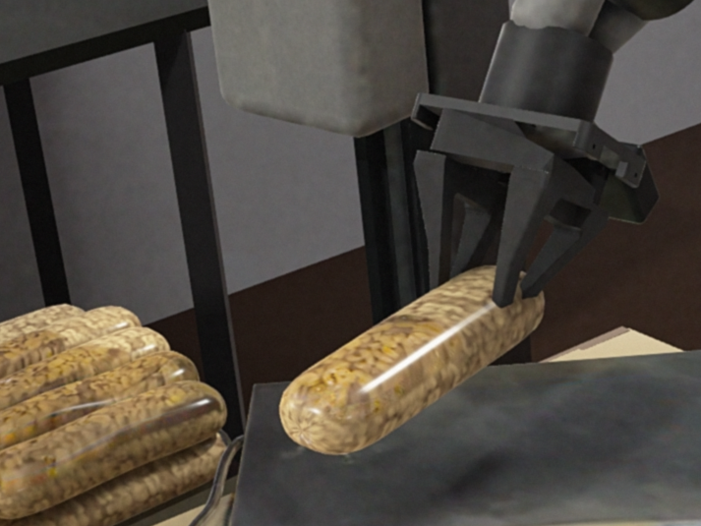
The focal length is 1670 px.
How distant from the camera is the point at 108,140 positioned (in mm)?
2702

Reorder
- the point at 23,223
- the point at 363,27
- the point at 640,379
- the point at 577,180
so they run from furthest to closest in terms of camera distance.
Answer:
the point at 23,223 > the point at 363,27 > the point at 640,379 > the point at 577,180

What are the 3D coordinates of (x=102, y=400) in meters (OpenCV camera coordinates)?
(-0.155, 0.086, 1.047)

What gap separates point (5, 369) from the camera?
1.10 m

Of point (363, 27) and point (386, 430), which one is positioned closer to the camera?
point (386, 430)

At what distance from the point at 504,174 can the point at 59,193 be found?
192.1 cm

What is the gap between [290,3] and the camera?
126.3 cm

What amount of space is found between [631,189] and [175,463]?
345 mm

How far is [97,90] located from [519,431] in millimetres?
1923

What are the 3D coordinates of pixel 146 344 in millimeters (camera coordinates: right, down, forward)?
(-135, 54, 1111)

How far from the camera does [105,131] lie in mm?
2695

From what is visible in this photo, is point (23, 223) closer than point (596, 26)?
No

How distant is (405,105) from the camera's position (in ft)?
4.24

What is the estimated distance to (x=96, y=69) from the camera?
265.4cm

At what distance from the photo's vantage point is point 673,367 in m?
0.89

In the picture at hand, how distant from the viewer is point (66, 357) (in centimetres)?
109.7

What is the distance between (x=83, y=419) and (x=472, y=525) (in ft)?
1.10
